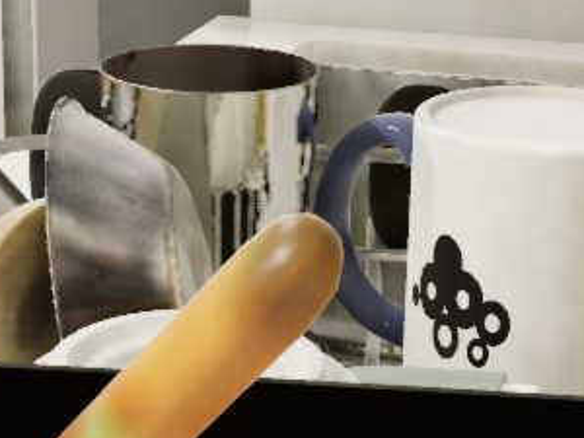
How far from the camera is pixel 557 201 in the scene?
52.4 centimetres

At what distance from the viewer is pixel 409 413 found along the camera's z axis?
325mm

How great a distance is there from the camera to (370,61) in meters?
1.368

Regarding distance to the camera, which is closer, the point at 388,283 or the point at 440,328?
the point at 440,328

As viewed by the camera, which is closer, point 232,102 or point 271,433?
point 271,433

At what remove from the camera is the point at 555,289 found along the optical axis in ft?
1.744

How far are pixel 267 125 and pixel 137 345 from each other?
0.574 ft

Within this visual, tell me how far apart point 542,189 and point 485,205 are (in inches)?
0.68

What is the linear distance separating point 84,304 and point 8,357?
0.85 inches

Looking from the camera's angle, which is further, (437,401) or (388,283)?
(388,283)

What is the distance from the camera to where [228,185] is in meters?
0.556

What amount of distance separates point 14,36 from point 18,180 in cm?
55.4

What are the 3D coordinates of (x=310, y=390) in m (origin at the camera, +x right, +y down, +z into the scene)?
(0.003, 0.030, 0.326)

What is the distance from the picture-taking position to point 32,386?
0.330m

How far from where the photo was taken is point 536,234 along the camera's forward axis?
52.7cm

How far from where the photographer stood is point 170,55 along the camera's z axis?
0.608 m

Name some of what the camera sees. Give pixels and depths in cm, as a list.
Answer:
- orange handled utensil [252, 294]: 25.6 cm

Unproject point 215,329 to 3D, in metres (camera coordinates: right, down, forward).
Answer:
(-0.011, 0.015, 0.260)
